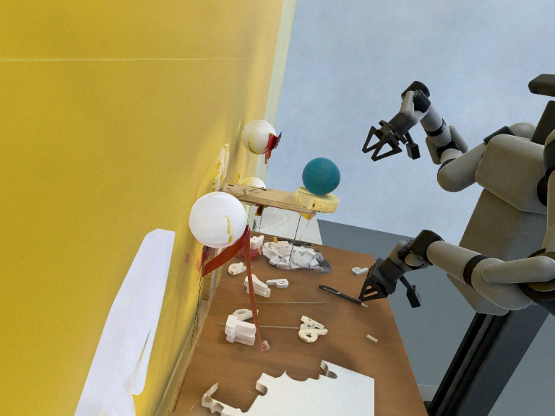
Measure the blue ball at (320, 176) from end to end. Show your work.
Physical span ≈ 8.1 cm
Endpoints: (307, 190), (334, 163)
Span in the image = √((334 - 307)² + (190 - 163)²) = 38 px
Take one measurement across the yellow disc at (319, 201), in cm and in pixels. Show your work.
Physical span ≈ 9.5 cm
Endpoints: (295, 195), (338, 206)
Span in the image = √((338 - 295)² + (206 - 195)²) = 44 px
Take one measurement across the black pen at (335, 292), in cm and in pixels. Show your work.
Physical span ≈ 14.6 cm
Endpoints: (317, 285), (367, 306)
Span in the image = √((367 - 317)² + (306 - 285)²) = 54 px
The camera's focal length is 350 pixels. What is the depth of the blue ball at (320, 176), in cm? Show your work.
Distance from the camera = focal length × physical span / span in the image = 350 × 8.1 / 38 = 74.6 cm
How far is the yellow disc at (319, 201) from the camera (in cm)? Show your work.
Distance from the camera = focal length × physical span / span in the image = 350 × 9.5 / 44 = 75.6 cm
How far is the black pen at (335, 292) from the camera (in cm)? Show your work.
Distance from the camera = focal length × physical span / span in the image = 350 × 14.6 / 54 = 94.6 cm
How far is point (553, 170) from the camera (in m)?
0.587
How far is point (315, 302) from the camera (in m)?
0.944
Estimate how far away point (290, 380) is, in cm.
68.5
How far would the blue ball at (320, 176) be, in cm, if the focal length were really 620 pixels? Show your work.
Distance from the camera = focal length × physical span / span in the image = 620 × 8.1 / 38 = 132.2 cm
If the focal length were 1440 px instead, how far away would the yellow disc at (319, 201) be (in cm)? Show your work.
Distance from the camera = focal length × physical span / span in the image = 1440 × 9.5 / 44 = 310.9 cm
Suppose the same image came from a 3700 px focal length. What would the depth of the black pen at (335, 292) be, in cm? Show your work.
Distance from the camera = focal length × physical span / span in the image = 3700 × 14.6 / 54 = 1000.4 cm
